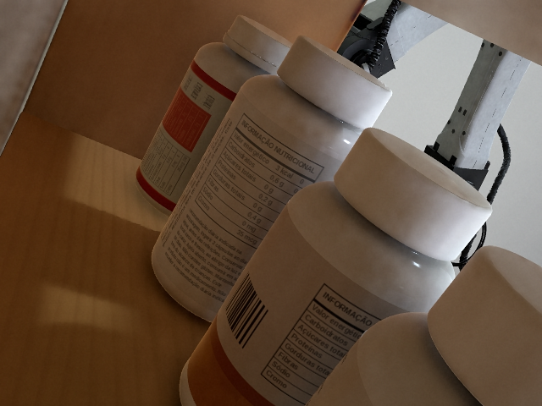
Operator: Estimate the distance from the camera to the spot at 385,272.
Robot: Close to 169 mm.
Operator: What is the Euclidean distance between the spot at 190,299 and the spot at 217,120?
Robot: 102 mm or so.
Operator: What's the depth to the spot at 177,174?
Robot: 324 mm or so.
Operator: Compare the depth of the spot at 190,299 and the spot at 406,359; which is closer to the camera?
Robot: The spot at 406,359 is in front.
Operator: How far is the spot at 411,189 from where the picture was taken?
Robot: It's about 167 mm away.
Operator: At what distance from the camera does the spot at 395,385 appear?
Robot: That's 117 mm.
Operator: Distance of the spot at 217,120 from camera < 600 mm? Write 1 for yes and 0 for no.
Robot: 1
